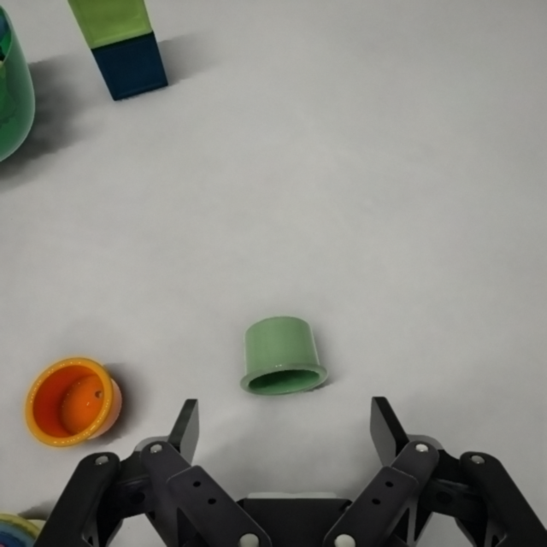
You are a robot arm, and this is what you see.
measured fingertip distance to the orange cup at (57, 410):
15.6 centimeters
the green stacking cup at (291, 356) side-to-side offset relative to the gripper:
0.5 centimeters to the right
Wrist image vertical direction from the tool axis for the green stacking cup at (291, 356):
Up
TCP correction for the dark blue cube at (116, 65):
14.4 centimeters to the left, 21.8 centimeters up
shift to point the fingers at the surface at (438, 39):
16.9 centimeters to the right, 26.7 centimeters up
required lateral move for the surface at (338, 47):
Right
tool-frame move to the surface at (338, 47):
6.1 centimeters to the right, 25.6 centimeters up, 26.1 centimeters forward
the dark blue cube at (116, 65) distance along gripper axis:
18.8 centimeters
